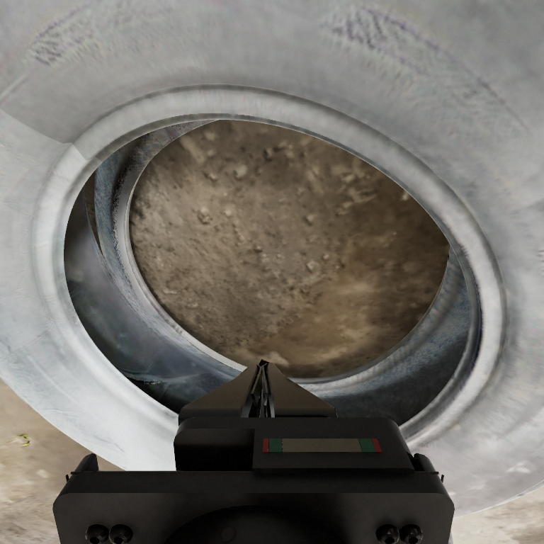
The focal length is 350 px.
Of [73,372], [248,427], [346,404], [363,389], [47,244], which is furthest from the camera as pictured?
[346,404]

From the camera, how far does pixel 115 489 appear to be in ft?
0.286

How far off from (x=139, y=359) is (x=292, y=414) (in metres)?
0.441

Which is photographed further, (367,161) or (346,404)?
(346,404)

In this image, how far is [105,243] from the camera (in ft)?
1.383

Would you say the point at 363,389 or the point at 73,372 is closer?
the point at 73,372

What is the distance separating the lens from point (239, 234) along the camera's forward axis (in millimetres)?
392

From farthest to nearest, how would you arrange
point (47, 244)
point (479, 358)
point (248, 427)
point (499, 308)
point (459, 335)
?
point (459, 335) > point (47, 244) > point (479, 358) > point (499, 308) > point (248, 427)

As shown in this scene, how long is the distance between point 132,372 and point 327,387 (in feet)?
0.890

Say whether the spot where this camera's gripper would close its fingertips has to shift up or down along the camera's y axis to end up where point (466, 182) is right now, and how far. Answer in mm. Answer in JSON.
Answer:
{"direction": "up", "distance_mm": 101}

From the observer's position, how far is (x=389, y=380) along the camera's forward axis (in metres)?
0.428

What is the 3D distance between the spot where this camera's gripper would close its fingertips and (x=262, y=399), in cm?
35.8

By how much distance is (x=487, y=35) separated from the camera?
4.90 inches

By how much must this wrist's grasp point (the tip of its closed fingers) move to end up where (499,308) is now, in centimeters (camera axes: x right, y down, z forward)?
(14.2, -3.6, 1.9)

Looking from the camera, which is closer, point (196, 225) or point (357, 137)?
point (357, 137)

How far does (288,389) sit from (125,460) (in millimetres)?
349

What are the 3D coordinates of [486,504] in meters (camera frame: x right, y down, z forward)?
(0.172, 0.187, 0.278)

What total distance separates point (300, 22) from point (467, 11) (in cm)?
6.0

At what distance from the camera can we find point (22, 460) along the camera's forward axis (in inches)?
32.57

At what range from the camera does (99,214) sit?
0.402m

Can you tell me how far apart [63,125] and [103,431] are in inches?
12.37

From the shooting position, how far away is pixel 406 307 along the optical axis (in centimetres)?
41.2

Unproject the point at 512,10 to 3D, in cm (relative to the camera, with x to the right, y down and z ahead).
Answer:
(8.2, -8.9, 11.8)

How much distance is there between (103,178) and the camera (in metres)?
0.372

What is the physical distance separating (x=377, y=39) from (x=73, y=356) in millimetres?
364

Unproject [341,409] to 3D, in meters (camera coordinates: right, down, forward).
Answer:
(0.099, 0.194, 0.490)

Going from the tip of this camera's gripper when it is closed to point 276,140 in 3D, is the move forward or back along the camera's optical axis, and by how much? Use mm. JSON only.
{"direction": "forward", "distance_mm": 138}
